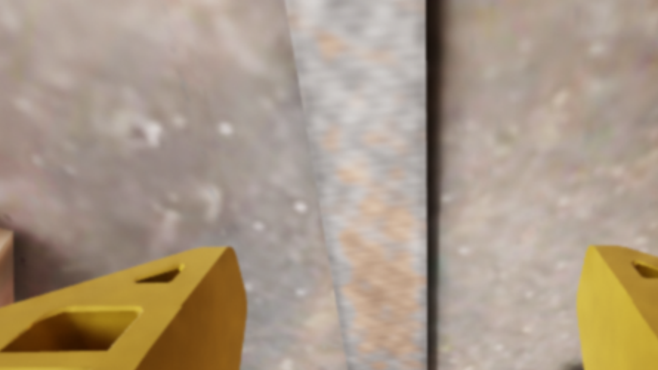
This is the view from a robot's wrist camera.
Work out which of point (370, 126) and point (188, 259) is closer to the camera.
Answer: point (188, 259)
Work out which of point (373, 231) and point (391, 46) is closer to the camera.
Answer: point (391, 46)
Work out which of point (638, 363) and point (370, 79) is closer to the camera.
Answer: point (638, 363)
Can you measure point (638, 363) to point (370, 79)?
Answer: 2.9 inches
